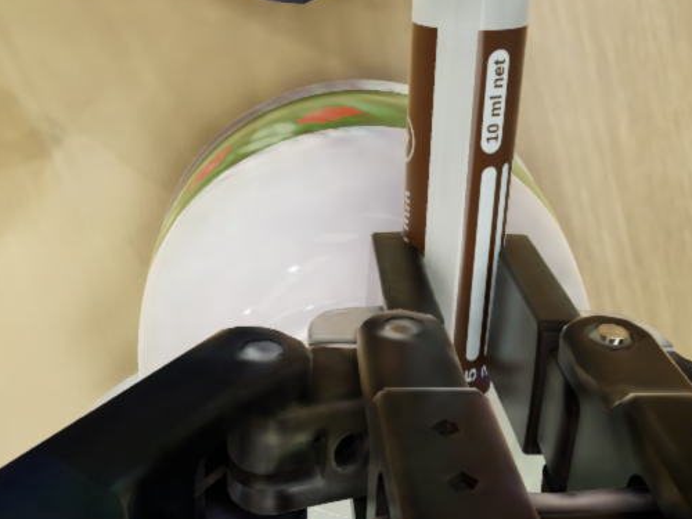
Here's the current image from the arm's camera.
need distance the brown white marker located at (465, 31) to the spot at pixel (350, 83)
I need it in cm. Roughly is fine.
13 cm
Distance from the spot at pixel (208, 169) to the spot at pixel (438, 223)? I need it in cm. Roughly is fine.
11 cm
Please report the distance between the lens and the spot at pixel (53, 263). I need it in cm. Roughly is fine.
29 cm
